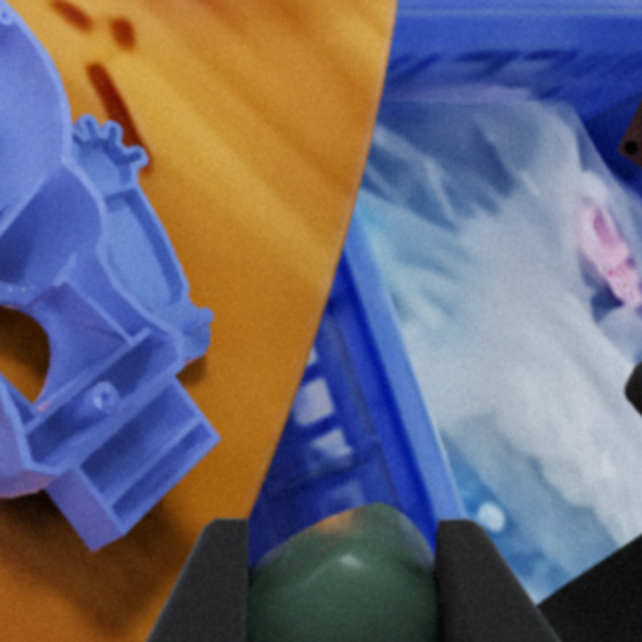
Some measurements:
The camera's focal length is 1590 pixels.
How far is the blue toy body shell at pixel (14, 201) from where the picture was taken (mm)? Just the number.
240
What distance is the surface at (610, 186) from the camera at (mm)? Just the number.
1257
Distance, the blue toy body shell at pixel (14, 201) to the surface at (610, 136) (mm)? Just the number.
1209
How distant is the surface at (610, 186) from the surface at (539, 323) (mm)? Just the number.
280
Straight-line distance, the surface at (430, 18) to the surface at (591, 50) (mm)? Just the number.
259
distance from camera to the surface at (610, 136) (mm)? Just the number.
1402
Which sits further from the lens, the surface at (591, 50) or the surface at (239, 549)?
surface at (591, 50)
What distance is the surface at (430, 18) from the camera at (mm)? Just the number.
964
